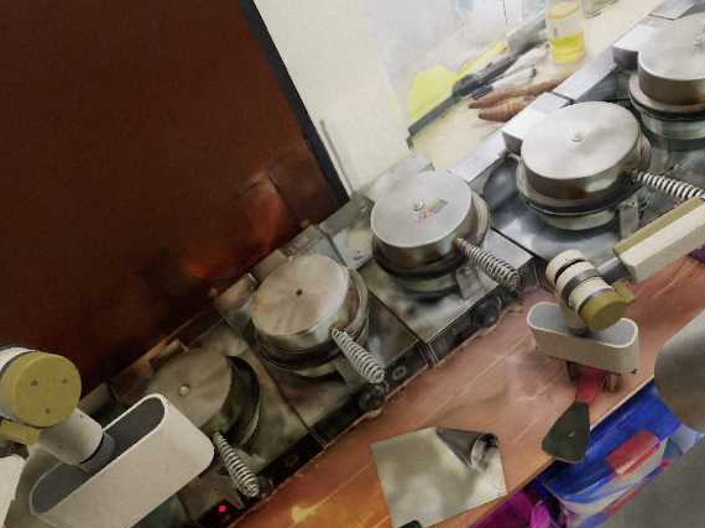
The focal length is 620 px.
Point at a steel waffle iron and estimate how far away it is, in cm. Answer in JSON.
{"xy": [429, 283], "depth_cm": 107.4}
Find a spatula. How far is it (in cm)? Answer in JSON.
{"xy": [572, 432], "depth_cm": 98.9}
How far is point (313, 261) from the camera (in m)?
1.07
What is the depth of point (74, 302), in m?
1.10
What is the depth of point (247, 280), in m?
1.22
